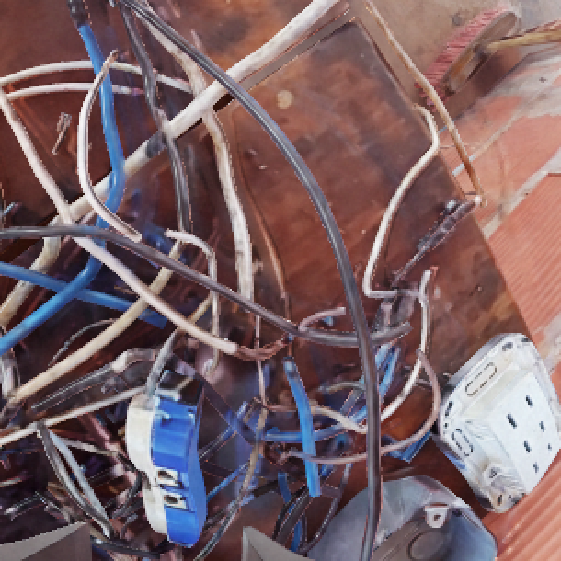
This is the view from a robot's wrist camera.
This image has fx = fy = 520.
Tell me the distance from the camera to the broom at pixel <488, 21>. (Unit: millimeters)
1018
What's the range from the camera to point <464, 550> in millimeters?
257
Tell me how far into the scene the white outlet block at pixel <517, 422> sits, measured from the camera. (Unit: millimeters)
229
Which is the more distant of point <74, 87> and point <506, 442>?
point <506, 442>
